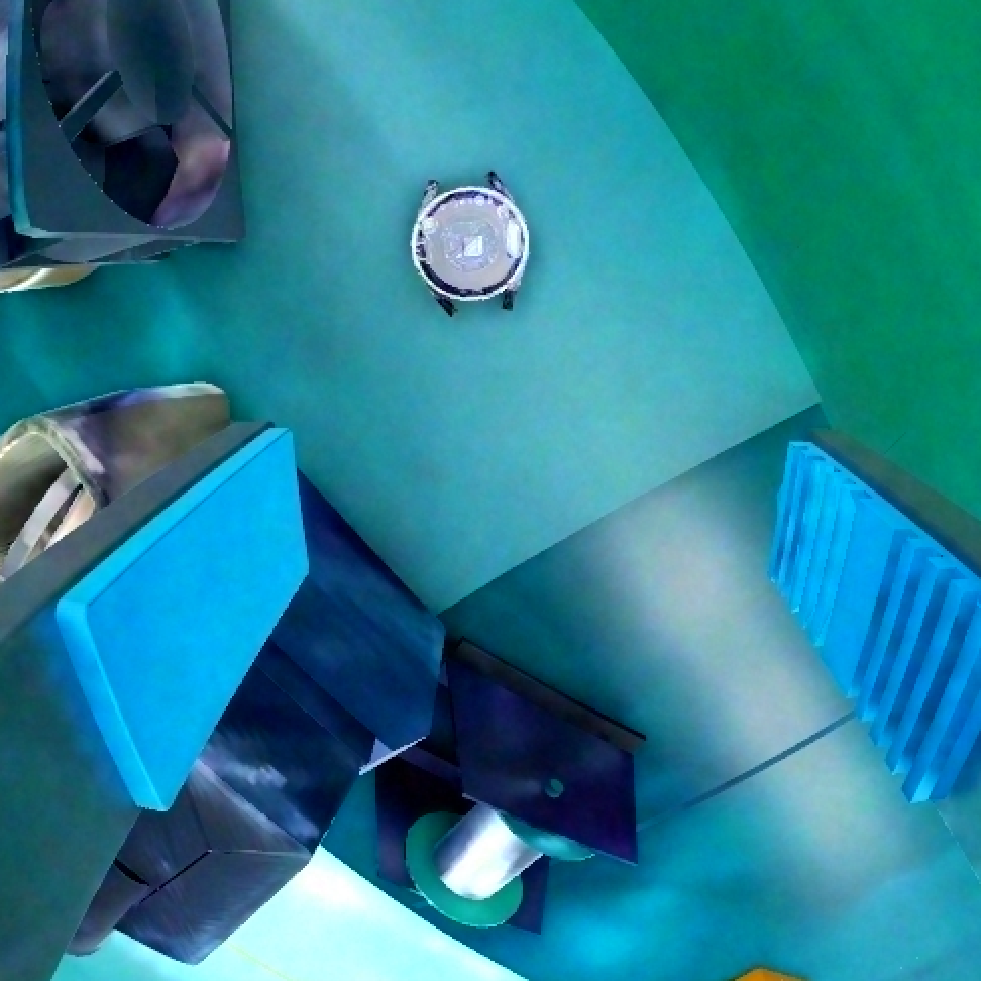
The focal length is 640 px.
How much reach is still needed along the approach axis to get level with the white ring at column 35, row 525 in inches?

5

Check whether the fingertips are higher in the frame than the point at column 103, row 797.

yes

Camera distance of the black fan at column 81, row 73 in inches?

5

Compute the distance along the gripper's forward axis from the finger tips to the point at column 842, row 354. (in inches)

7

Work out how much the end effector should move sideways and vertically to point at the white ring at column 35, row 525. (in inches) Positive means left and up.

8, -2

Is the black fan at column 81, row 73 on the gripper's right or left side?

left

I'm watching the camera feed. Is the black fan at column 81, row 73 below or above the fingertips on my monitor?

above

